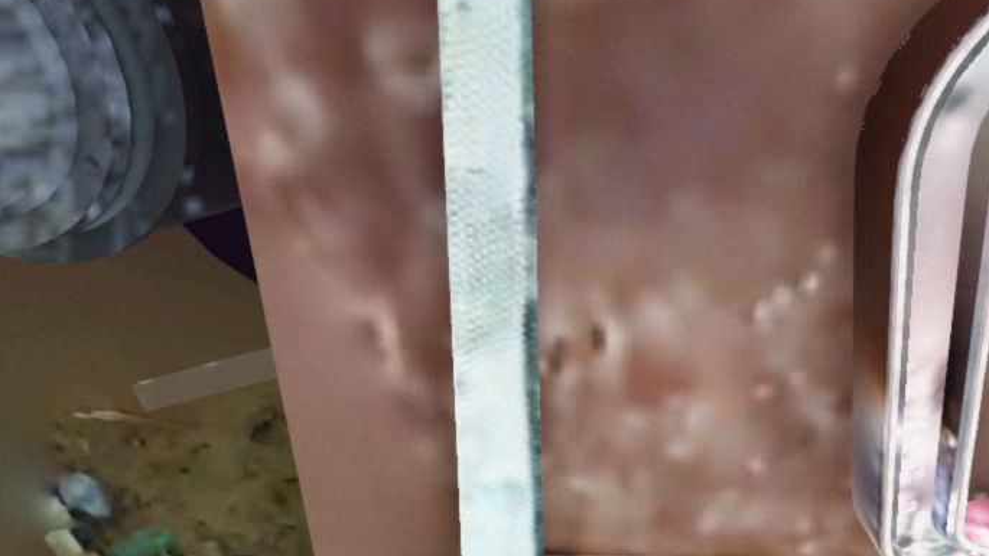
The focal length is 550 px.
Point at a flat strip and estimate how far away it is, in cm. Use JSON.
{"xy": [480, 334], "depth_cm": 10.0}
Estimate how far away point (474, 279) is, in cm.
9.6
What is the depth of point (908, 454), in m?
0.098
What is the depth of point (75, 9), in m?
0.198
